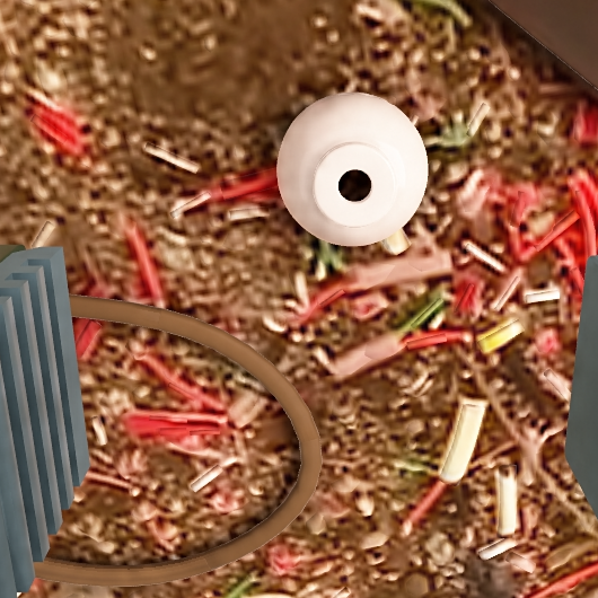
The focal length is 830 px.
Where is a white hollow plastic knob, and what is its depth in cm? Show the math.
Position in the image: (318, 146)
Endpoints: (352, 92), (352, 245)
Apparent size = 245 - 92 = 153 px
Real size ≈ 3.4 cm
Distance = focal length * real size / apparent size = 830 * 3.4 / 153 = 18.4 cm
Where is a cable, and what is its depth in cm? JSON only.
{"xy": [106, 579], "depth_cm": 22.9}
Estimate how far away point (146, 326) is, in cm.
20.4
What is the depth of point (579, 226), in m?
0.203
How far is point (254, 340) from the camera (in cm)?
21.1
